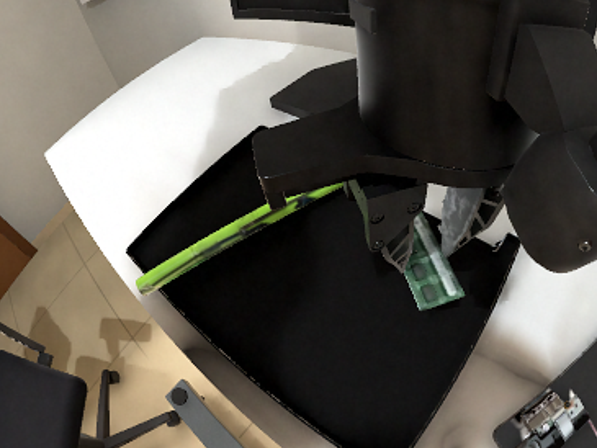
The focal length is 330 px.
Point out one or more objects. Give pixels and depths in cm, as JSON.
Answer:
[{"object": "green battery pack", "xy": [269, 216], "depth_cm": 30.4}]

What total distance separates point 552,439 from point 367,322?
17.6 cm

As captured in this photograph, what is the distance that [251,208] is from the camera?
1.145 ft

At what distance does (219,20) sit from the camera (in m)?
0.719

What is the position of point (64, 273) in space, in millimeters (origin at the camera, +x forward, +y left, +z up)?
(1459, 1282, -239)

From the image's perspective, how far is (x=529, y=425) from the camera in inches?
6.11

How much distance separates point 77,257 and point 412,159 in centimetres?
189.3

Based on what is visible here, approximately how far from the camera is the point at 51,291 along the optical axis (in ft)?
4.611

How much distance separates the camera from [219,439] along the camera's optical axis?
2.493 feet

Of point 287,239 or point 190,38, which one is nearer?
point 287,239

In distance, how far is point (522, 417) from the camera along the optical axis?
16.3cm

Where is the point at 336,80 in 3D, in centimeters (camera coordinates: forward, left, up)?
(44.7, -5.1, 21.0)

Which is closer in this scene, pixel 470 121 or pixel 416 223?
pixel 470 121

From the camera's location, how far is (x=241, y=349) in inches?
10.06

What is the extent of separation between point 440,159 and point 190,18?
975 mm

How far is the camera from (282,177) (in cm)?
9.7

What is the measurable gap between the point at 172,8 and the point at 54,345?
149.6 centimetres

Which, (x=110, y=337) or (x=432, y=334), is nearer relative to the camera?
(x=432, y=334)
